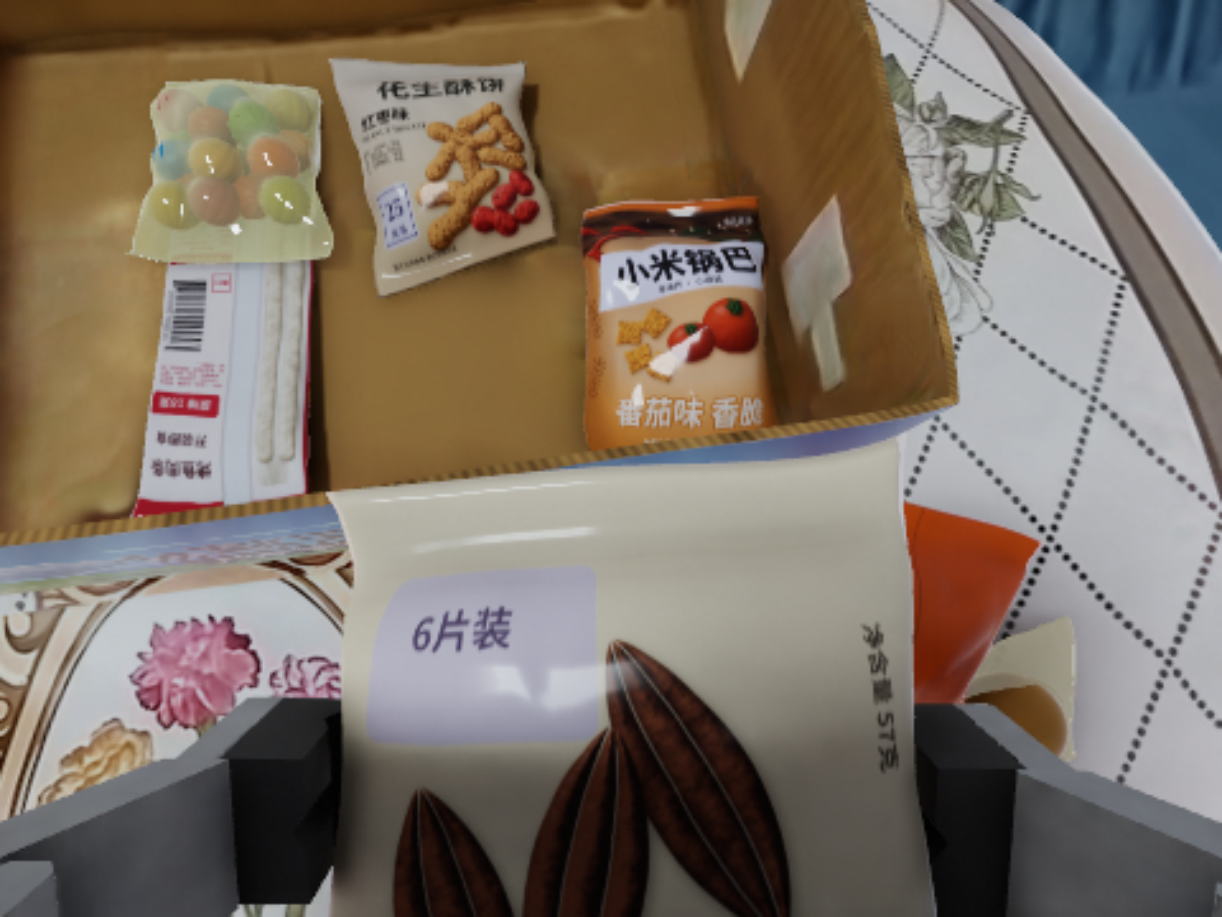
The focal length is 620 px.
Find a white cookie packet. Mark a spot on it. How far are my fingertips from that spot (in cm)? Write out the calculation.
Where the fingertips would meet: at (613, 744), depth ≈ 8.8 cm
White cookie packet: at (469, 123), depth ≈ 25.2 cm
Ahead = object depth - fingertip depth = 25.2 - 8.8 = 16.4 cm
Right of the fingertips ≈ -5.1 cm
Down from the fingertips ≈ -17.6 cm
Total distance = sqrt(ahead^2 + right^2 + down^2) = sqrt(16.4^2 + (-5.1)^2 + (-17.6)^2) = 24.6 cm
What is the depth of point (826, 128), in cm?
19.8
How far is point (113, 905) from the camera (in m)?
0.060
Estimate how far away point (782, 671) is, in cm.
6.9
